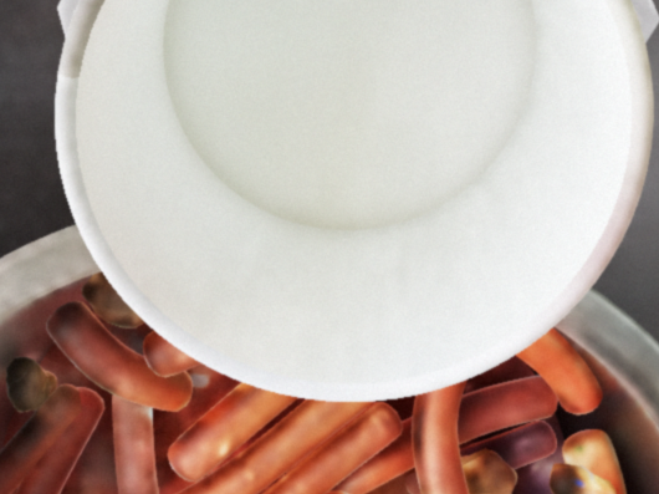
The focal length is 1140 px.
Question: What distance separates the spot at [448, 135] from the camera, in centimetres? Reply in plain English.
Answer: 22.3 cm from the camera.

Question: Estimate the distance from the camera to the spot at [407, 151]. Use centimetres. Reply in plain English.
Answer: It's roughly 22.5 cm from the lens.

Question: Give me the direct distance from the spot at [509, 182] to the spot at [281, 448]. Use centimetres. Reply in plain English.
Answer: Best guess: 23.9 cm.

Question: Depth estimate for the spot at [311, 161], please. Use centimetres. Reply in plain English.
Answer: It's about 22.6 cm away.

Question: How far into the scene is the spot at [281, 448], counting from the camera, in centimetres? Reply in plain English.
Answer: It's about 43.1 cm away.

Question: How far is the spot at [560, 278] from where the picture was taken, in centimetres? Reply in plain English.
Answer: The camera is 18.3 cm from the spot at [560, 278].

